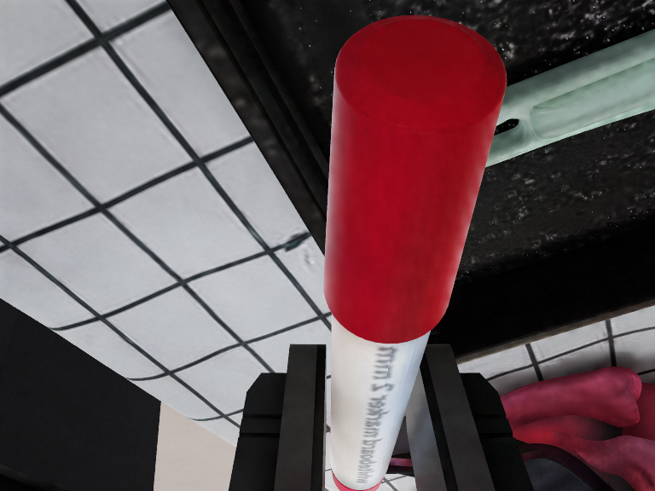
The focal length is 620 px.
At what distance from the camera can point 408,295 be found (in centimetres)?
6.6

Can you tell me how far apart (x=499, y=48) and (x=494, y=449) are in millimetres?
123

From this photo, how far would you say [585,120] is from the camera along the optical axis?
0.591ft

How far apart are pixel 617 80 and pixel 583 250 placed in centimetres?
8.8

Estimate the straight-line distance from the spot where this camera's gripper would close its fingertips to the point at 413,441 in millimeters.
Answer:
11

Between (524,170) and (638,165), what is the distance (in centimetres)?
4.1

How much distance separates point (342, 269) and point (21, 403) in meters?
0.362

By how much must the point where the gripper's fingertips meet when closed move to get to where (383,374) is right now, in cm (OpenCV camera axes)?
(0.0, -1.2, -2.7)

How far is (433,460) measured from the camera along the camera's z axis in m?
0.094

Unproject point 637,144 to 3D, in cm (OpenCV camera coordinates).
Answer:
(10.5, -3.4, 20.9)

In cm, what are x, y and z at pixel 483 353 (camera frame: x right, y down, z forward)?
(6.0, 4.1, 23.6)

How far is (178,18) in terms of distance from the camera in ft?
0.408

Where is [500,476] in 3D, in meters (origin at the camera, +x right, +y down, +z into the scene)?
(0.026, 0.034, 0.091)

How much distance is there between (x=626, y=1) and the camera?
17.1 centimetres

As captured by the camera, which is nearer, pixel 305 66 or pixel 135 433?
pixel 305 66

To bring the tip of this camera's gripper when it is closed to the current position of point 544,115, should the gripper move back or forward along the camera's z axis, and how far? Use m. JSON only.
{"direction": "forward", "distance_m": 0.066}

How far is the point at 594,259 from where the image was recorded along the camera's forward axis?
9.43 inches

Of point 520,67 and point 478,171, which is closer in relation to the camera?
point 478,171

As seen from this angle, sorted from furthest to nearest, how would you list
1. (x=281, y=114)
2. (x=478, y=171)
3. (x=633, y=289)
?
(x=633, y=289) > (x=281, y=114) > (x=478, y=171)

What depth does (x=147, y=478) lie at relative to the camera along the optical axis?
1.428 ft

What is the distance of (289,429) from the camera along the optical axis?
0.307 ft

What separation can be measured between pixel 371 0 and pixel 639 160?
0.379 ft

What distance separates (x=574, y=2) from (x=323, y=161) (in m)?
0.084

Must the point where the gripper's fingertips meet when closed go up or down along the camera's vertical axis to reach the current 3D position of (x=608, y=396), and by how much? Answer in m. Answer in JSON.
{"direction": "down", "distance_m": 0.046}

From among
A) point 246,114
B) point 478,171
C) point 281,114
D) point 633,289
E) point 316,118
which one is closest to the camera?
point 478,171

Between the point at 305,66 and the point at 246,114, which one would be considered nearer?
the point at 246,114

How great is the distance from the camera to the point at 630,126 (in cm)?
20.3
